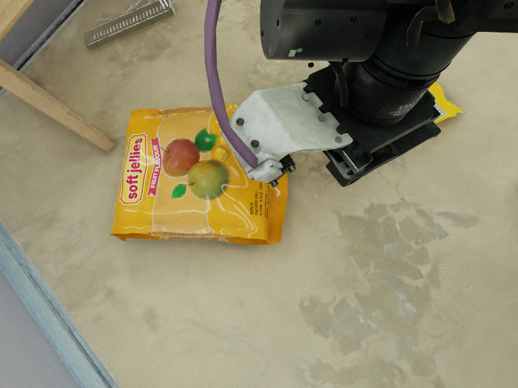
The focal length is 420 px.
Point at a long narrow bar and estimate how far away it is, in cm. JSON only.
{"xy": [122, 25], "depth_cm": 56.8}
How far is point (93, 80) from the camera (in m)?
0.570
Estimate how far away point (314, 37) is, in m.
0.221
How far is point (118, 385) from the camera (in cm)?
40.9
